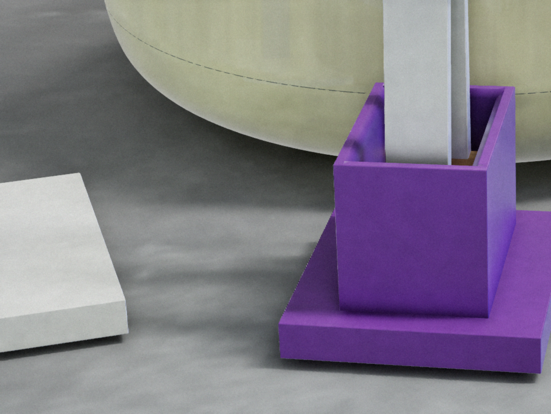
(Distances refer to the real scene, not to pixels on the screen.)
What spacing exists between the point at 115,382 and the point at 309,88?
0.404 ft

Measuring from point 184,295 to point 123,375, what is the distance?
4.6cm

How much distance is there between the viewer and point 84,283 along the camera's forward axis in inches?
21.32

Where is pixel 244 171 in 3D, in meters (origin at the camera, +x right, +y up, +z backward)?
(-0.010, 0.011, -0.638)

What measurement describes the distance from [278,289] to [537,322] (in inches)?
3.29

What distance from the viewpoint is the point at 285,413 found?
498 mm

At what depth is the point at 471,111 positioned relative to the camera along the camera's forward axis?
0.547m

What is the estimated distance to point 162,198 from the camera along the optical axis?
2.044 feet

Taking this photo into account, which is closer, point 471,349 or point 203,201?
point 471,349

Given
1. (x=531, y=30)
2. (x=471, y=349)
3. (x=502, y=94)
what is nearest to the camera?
(x=471, y=349)

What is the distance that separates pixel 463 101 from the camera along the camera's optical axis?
0.537 meters

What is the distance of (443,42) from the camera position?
0.499 m

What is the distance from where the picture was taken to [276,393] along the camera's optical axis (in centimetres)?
50.7

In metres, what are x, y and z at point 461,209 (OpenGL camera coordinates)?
(0.045, -0.001, -0.500)

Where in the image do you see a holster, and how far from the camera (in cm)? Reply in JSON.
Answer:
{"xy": [488, 268], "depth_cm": 50.6}

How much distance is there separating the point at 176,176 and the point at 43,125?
0.068m

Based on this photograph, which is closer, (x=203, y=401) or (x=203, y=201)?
(x=203, y=401)

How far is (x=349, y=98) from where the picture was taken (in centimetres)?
59.3
